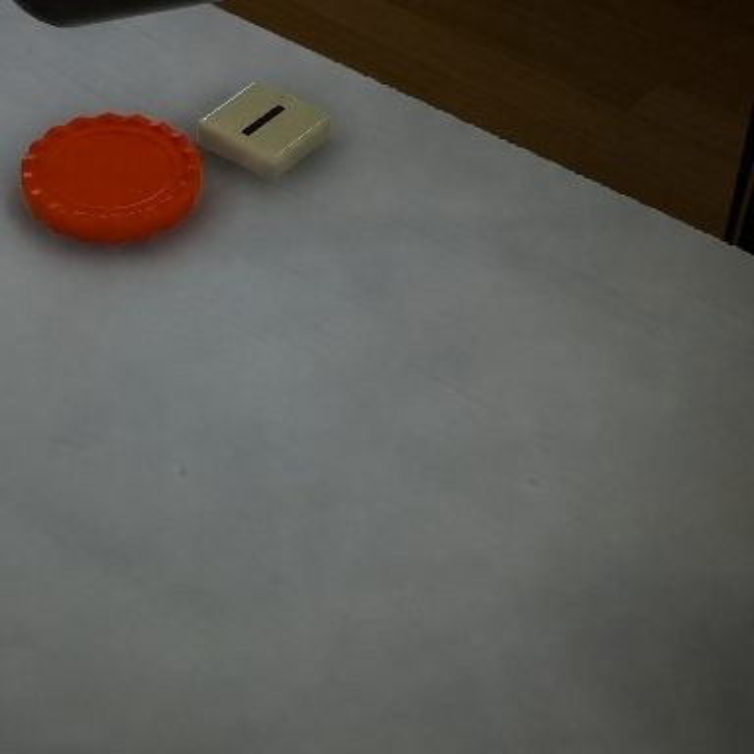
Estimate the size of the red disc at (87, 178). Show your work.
True span: about 3.2 cm
Endpoints: (19, 178), (202, 178)
Span in pixels = 202 - 19 = 183 px
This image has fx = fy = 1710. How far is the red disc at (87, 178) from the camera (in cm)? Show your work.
Depth = focal length * true span / span in pixels = 1710 * 3.2 / 183 = 29.9 cm
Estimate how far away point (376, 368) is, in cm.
27.8
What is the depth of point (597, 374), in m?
0.28
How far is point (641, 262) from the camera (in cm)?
29.8
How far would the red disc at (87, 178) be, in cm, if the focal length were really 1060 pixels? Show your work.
Depth = focal length * true span / span in pixels = 1060 * 3.2 / 183 = 18.5 cm
